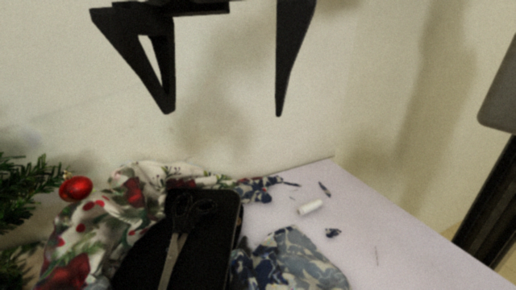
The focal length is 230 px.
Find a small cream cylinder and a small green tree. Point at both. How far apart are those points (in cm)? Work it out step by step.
Small cream cylinder: pixel (317, 204), depth ≈ 44.7 cm
Small green tree: pixel (76, 188), depth ≈ 26.0 cm
Difference in the image plane ≈ 33.2 cm
Depth difference = 44.7 − 26.0 = 18.7 cm
Straight-line distance = √(difference in the image plane² + depth difference²) = √(33.2² + 18.7²) = 38.1 cm
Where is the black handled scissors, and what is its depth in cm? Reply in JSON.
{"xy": [189, 221], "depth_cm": 35.6}
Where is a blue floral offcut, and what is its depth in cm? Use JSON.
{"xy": [255, 192], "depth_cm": 48.5}
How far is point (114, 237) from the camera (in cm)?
30.6
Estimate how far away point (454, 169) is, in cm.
106.2
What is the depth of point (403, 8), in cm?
52.5
